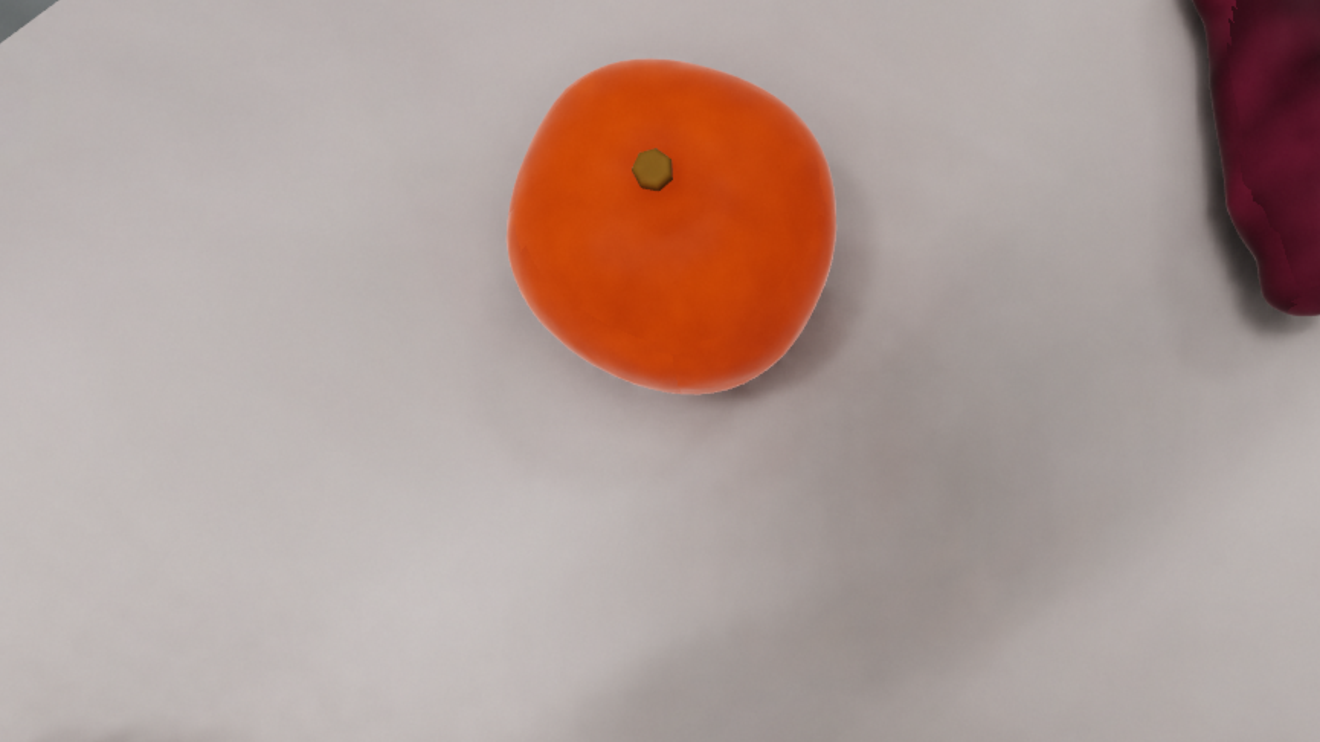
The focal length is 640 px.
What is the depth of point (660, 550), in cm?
17.7
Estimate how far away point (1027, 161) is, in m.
0.182
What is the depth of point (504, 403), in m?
0.179
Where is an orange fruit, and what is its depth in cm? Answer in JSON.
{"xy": [643, 159], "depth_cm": 12.5}
